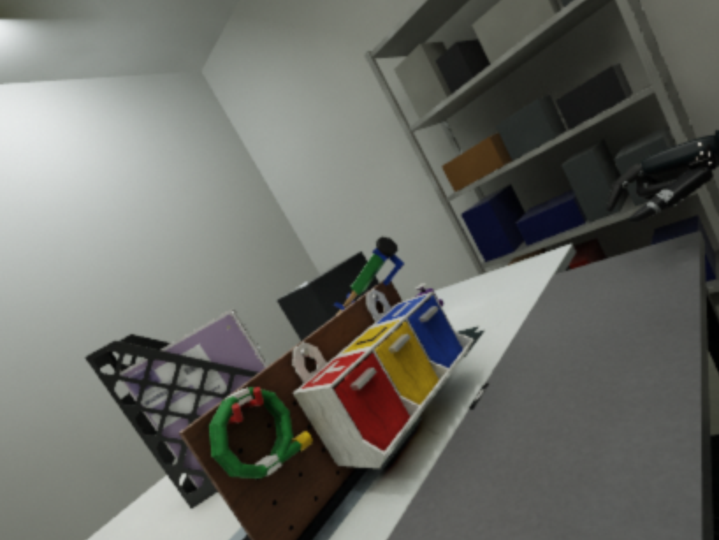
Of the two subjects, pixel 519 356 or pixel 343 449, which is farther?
pixel 519 356

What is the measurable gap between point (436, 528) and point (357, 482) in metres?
0.155

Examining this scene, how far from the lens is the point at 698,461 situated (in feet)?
0.916

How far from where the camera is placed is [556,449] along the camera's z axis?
1.190 ft

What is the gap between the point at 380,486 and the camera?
453mm

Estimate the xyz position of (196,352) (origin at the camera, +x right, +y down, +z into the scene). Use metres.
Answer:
(-0.279, 0.142, 0.682)

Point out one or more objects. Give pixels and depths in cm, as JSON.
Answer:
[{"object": "purple spiral book", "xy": [204, 342], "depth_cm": 68.5}, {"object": "blue bin", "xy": [445, 345], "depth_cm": 55.7}, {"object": "hose", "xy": [287, 447], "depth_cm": 41.0}, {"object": "black rack", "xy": [129, 349], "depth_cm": 65.8}, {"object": "case", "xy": [324, 421], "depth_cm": 44.7}]

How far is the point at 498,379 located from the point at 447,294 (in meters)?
0.590

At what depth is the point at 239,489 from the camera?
15.64 inches

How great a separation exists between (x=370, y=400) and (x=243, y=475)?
0.149m

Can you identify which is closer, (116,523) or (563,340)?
(563,340)

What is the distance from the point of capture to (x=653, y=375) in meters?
0.387

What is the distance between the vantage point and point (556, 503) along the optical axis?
1.011 feet

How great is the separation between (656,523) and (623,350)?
235 mm

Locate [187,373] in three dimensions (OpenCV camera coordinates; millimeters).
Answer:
(-293, 178, 679)

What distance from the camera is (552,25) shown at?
1.634 metres

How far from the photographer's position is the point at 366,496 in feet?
1.470

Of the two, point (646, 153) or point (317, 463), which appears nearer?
point (317, 463)
